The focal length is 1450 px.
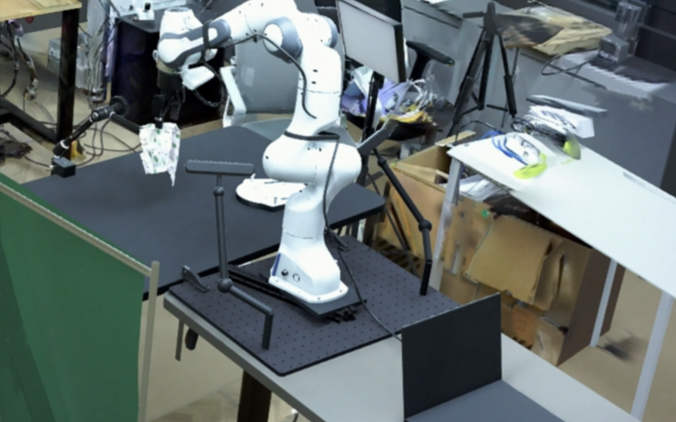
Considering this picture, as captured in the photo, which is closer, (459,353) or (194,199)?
(459,353)

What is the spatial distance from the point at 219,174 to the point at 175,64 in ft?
1.513

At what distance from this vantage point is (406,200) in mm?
4013

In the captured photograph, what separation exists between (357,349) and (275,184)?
2.939 feet

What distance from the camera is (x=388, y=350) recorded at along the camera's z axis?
146.01 inches

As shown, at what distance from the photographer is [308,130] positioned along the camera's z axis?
3.672 m

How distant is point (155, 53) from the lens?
410.1 centimetres

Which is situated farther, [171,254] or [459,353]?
[171,254]

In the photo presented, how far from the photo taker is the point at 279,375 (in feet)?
11.587

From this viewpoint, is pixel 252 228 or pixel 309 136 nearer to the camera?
pixel 309 136

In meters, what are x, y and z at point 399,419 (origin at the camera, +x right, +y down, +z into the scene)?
(0.146, 0.495, 3.437)

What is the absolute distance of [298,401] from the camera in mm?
3451

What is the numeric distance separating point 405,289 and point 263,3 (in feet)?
2.876

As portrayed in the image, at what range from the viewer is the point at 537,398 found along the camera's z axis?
3600mm

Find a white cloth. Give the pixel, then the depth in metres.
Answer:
[161, 147], 4.140 metres

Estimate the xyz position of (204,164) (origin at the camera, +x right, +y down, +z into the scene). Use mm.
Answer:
(-329, -114, 3571)

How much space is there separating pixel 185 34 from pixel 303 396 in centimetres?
104.1

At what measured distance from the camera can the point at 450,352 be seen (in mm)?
3480
